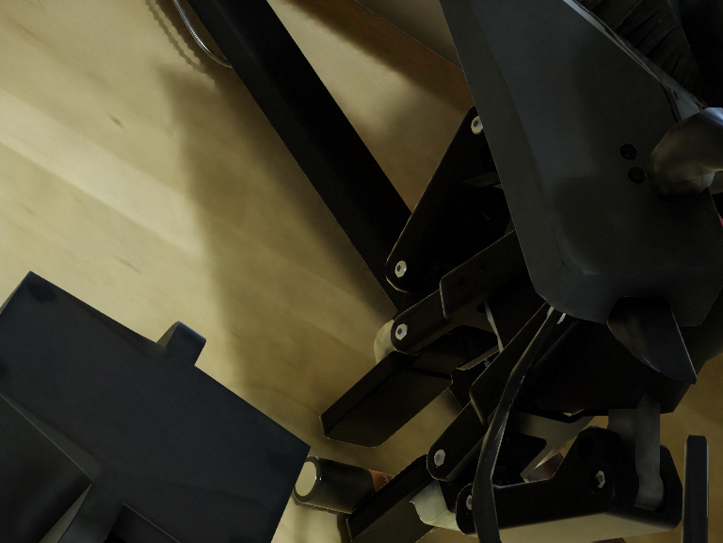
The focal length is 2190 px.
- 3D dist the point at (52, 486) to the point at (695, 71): 7 in.
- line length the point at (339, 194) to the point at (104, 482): 8 in.
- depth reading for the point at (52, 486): 20 in.
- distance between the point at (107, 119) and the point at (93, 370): 6 in.
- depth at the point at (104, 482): 20 in.
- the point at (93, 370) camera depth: 21 in.
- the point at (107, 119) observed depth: 27 in.
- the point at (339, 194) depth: 28 in.
